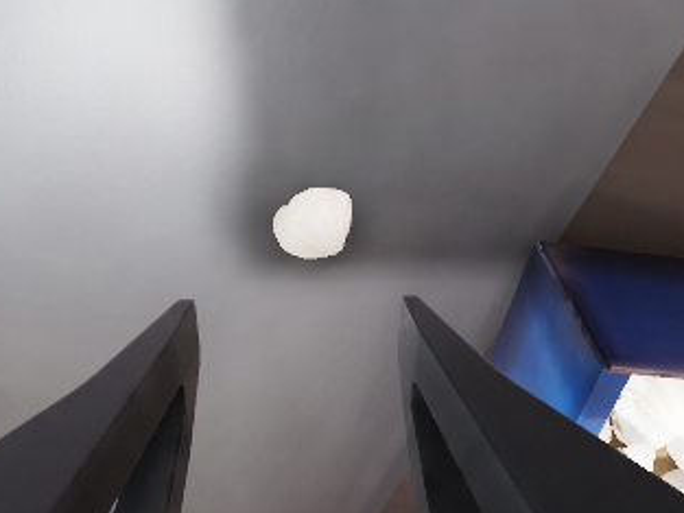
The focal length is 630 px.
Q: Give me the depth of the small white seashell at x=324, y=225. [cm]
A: ~14.1 cm.
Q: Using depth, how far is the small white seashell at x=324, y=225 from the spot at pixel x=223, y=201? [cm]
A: ~2.4 cm.
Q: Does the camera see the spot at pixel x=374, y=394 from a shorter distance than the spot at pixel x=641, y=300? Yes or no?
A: No.
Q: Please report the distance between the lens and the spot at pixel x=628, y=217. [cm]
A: ~15.3 cm.
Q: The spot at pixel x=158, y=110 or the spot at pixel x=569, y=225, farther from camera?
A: The spot at pixel x=569, y=225.
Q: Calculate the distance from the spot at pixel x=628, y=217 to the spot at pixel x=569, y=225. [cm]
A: ~1.4 cm.
